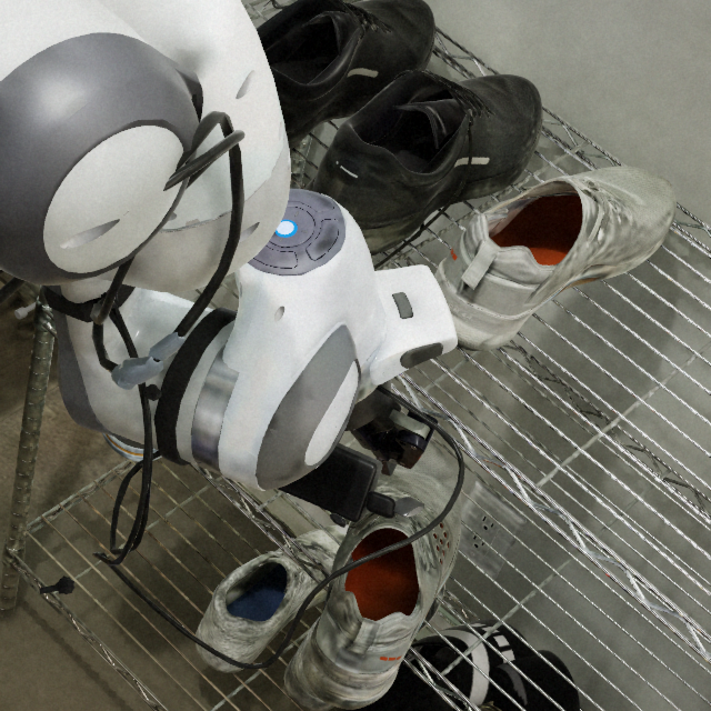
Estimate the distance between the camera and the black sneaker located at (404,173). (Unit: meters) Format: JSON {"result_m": 1.36}
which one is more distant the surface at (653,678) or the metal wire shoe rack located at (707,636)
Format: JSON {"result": "surface at (653,678)"}
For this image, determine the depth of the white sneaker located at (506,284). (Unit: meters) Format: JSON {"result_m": 1.32}
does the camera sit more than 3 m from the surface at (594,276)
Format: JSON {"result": false}
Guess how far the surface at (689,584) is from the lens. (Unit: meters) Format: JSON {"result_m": 1.86}
